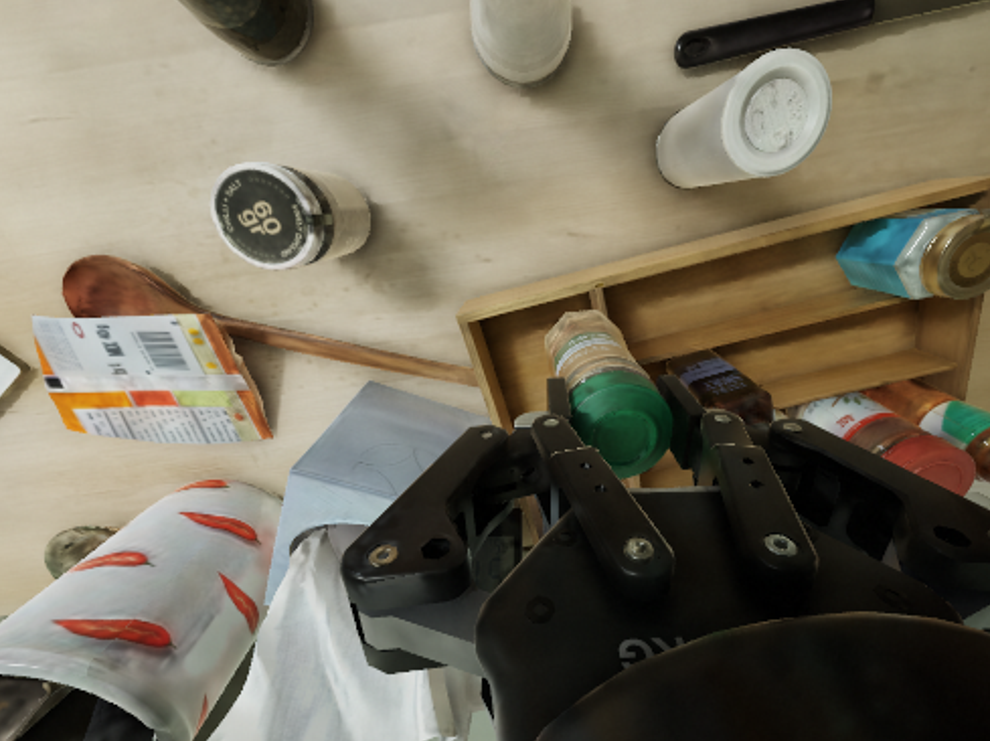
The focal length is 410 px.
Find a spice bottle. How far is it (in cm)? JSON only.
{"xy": [592, 347], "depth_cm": 18.3}
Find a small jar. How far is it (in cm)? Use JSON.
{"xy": [326, 189], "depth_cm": 24.1}
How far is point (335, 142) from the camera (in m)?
0.279
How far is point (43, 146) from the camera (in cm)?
27.3
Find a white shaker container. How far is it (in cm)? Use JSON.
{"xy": [798, 98], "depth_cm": 18.7}
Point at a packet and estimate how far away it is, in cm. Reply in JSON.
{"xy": [181, 371], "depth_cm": 30.0}
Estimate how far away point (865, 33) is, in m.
0.267
